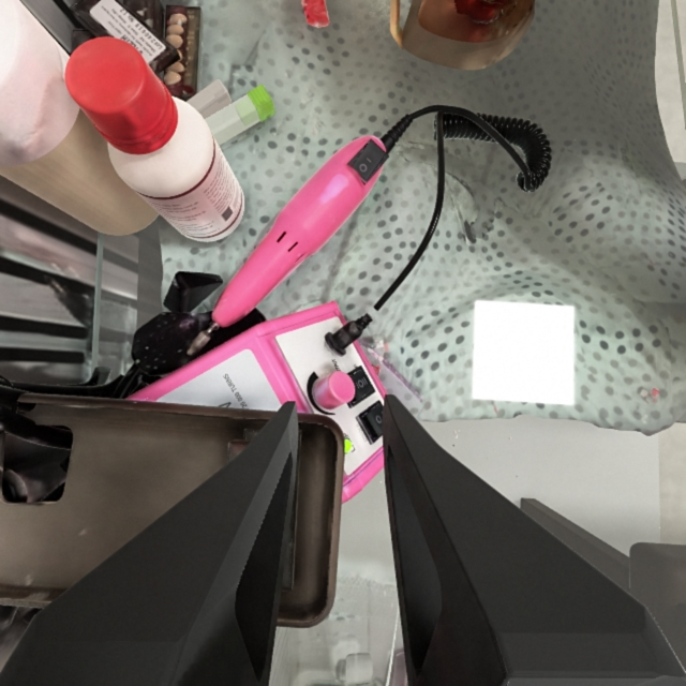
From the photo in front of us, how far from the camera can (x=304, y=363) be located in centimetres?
17.1

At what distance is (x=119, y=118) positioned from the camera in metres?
0.130

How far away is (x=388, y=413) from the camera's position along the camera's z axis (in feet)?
0.333

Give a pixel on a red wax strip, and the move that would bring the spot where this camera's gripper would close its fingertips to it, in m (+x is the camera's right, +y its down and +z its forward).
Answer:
(314, 16), offset (-0.017, -0.223, 0.117)

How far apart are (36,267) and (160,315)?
0.214 feet

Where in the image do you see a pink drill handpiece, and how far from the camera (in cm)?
(311, 214), 19.5 cm

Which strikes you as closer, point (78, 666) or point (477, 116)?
point (78, 666)

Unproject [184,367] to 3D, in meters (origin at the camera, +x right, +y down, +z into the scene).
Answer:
(-0.067, 0.010, 0.161)

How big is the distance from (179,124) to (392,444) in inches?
5.90

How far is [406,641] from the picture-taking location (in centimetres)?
8.4

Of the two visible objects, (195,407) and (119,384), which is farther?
(119,384)

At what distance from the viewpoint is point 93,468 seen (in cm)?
15.6

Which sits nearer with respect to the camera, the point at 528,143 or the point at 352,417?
the point at 352,417

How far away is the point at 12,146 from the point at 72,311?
0.345 ft

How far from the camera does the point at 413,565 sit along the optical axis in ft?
0.291

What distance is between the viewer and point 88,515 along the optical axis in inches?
6.07

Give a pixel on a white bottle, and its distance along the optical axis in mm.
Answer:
(218, 202), 190 mm

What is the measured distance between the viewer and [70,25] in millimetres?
225

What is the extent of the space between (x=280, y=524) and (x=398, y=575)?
1.24 inches

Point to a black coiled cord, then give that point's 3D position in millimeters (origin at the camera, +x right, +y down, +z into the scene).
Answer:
(472, 121), at (74, -127, 217)

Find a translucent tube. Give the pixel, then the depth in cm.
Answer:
(227, 128), 22.2 cm

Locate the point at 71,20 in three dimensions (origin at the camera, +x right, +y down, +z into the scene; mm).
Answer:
(-162, -192, 226)
